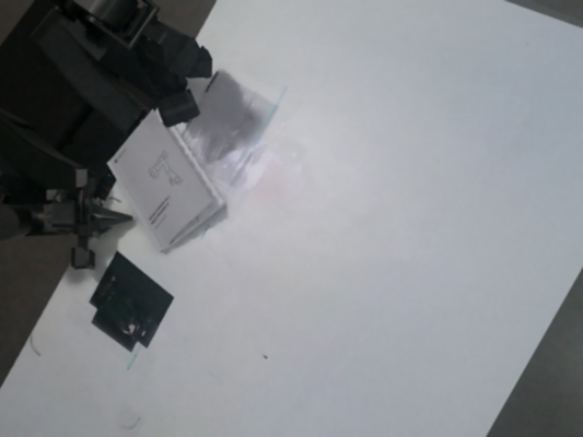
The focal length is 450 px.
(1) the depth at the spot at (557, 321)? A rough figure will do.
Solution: Roughly 1.32 m.
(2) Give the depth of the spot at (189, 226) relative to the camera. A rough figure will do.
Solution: Depth: 0.83 m.
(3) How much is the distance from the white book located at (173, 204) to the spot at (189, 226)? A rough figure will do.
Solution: ~0.05 m
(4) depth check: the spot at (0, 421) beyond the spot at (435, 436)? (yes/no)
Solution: yes
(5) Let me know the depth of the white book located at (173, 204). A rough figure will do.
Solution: The white book located at (173, 204) sits about 0.82 m away.
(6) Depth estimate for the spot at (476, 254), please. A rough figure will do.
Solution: I'd estimate 0.71 m.
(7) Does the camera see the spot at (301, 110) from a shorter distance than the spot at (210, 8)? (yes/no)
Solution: yes
